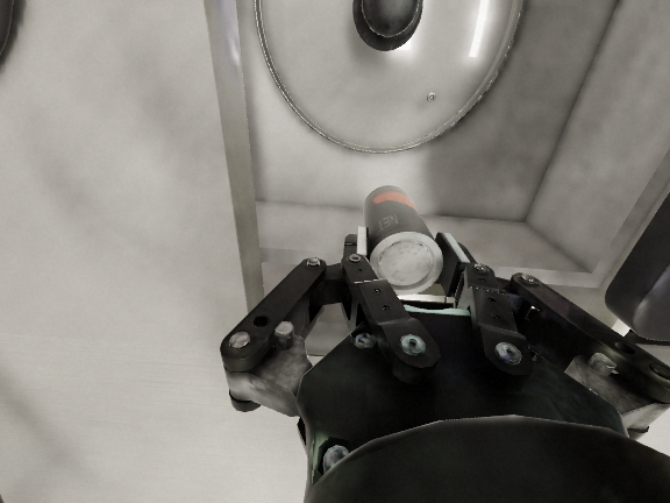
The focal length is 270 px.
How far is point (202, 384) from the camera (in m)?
0.242
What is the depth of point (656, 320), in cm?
14.1
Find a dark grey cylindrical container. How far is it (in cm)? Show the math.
Location: (376, 209)
Opposite edges: (364, 215), (416, 208)
Apparent span = √((416 − 364)² + (215 − 208)²) = 52 px
Physical span ≈ 3.7 cm
Distance = focal length × physical span / apparent span = 270 × 3.7 / 52 = 19.2 cm
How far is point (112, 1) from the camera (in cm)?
11.6
